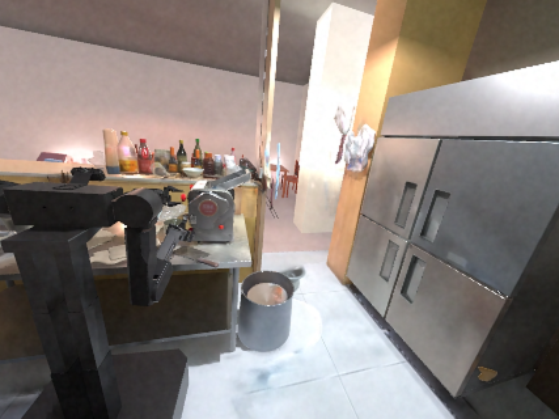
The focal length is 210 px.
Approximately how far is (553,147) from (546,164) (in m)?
0.070

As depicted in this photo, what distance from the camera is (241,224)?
1.743 metres

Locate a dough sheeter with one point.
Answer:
(212, 223)

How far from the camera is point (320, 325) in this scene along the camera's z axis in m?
1.802

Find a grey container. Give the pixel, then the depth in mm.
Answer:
(259,318), 1449 mm

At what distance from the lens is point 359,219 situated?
6.812ft

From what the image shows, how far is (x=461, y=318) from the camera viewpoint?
3.820 feet

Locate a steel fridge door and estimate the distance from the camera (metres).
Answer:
[373,244], 1.872 metres

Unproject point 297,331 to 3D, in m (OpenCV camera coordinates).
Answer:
(0.156, 1.008, 1.722)

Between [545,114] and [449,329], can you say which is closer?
[545,114]

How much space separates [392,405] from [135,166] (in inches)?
97.42

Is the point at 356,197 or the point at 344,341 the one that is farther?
the point at 356,197

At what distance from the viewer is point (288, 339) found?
5.404ft

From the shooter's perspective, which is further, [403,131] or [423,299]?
[403,131]

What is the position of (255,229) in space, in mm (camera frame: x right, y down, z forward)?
(-220, 195, 2024)

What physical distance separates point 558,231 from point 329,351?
1.479m

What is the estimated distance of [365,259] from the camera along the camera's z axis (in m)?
1.973

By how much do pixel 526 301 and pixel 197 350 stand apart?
1.992m

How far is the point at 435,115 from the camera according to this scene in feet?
4.378

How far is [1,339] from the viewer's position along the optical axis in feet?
4.231
